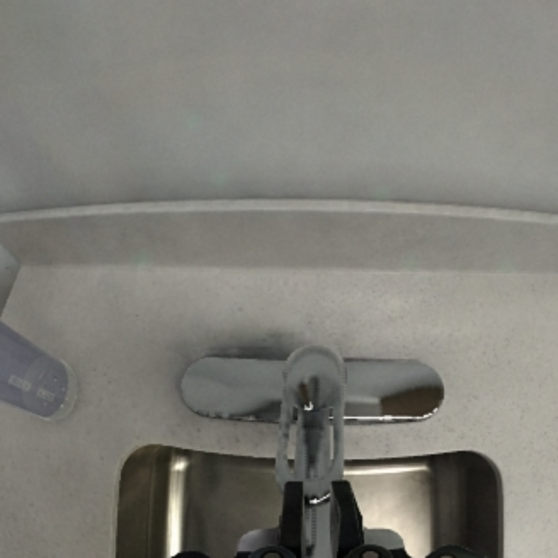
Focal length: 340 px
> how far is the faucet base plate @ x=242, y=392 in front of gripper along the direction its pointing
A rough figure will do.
0.19 m
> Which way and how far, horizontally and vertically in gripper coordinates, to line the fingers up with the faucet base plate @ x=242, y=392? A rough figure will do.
0.06 m left, 0.02 m down
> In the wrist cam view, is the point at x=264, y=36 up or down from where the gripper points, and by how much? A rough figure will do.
0.23 m up
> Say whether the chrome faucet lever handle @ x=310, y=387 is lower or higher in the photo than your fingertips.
Higher
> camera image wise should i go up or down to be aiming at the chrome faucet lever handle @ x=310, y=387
Up
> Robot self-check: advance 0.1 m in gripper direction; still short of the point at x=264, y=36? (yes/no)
No
